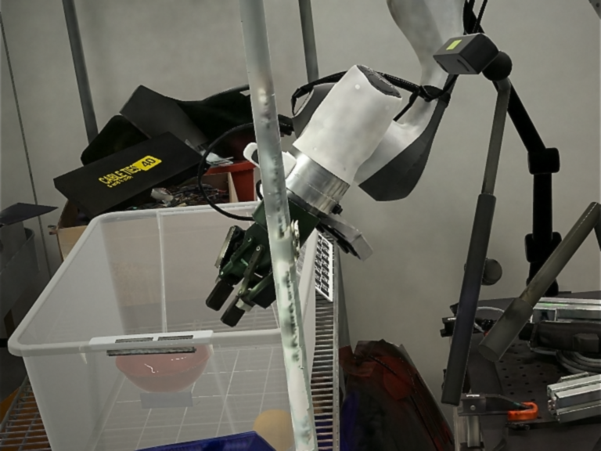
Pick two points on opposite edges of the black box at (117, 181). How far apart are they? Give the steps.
True size: about 25.6 cm
Edges: (70, 201), (194, 150)
Size in pixels = sqrt((194 - 70)^2 + (201 - 150)^2) = 134 px
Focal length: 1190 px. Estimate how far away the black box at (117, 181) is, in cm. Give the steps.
Distance = focal length * true size / size in pixels = 1190 * 25.6 / 134 = 227.3 cm
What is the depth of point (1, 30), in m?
2.633
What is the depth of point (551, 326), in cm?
178.0
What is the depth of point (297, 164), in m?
1.432
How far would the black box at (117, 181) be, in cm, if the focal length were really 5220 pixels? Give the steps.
Distance = focal length * true size / size in pixels = 5220 * 25.6 / 134 = 997.3 cm
